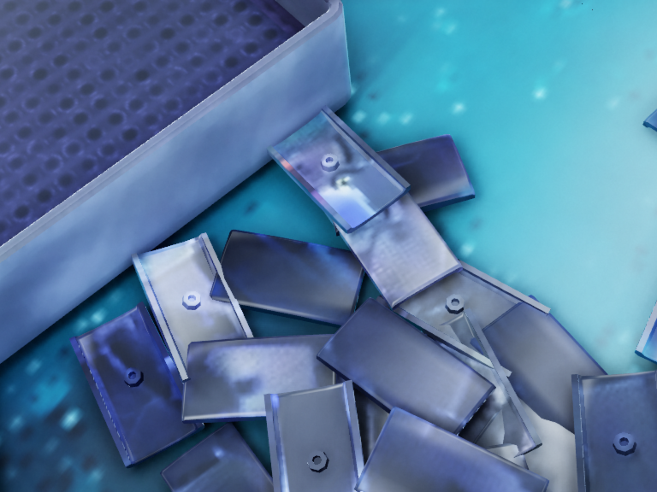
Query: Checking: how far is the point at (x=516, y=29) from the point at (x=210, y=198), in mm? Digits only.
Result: 76
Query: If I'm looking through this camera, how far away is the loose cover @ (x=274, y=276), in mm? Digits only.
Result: 188
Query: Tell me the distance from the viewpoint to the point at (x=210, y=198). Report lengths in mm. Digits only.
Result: 194
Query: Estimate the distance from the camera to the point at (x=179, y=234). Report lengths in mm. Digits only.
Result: 197
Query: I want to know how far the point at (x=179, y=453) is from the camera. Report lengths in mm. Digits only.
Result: 177
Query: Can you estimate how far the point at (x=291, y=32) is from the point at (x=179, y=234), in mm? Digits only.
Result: 46
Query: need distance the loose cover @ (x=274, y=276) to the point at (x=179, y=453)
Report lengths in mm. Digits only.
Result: 37
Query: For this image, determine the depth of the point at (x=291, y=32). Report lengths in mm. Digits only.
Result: 196
